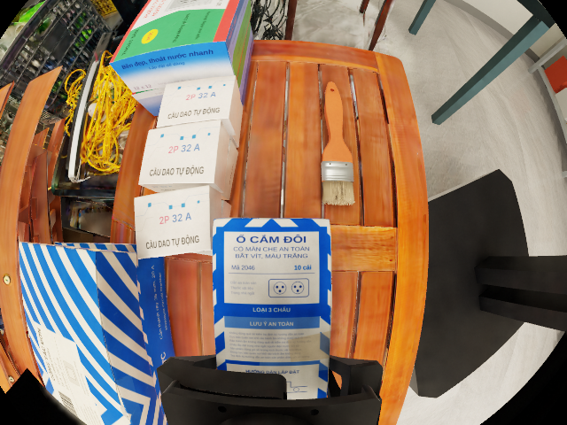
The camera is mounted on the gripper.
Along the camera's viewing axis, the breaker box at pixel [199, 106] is 185 millimeters out.
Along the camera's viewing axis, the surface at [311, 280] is 139 millimeters out.
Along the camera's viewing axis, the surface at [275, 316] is 134 millimeters out.
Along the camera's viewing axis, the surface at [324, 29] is 877 millimeters out.
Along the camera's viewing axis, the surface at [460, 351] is 444 millimeters out.
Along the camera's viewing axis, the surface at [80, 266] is 102 millimeters out.
